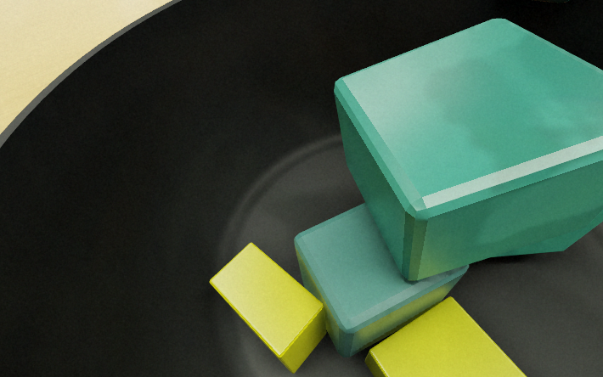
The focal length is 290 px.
3 centimeters — is the teal block near (480, 172) closer than that to the camera? Yes or no?

No

What's the distance between the surface at (522, 325) and the teal block near (480, 172)? Answer in cm. Roughly is fine.

7 centimeters

How far is the surface at (522, 325) from where the picture was taken? Answer in cm. Roughly is fine.

8 centimeters

The surface at (375, 177) is it farther from camera than the surface at (600, 374)? Yes or no?

No

Estimate the distance from the camera to the surface at (139, 146). Answer in cm. Roughly is fine.

8 centimeters

How far do you reckon the surface at (313, 189) is from the surface at (600, 374)? Answer in cm. Roughly is fine.

10 centimeters

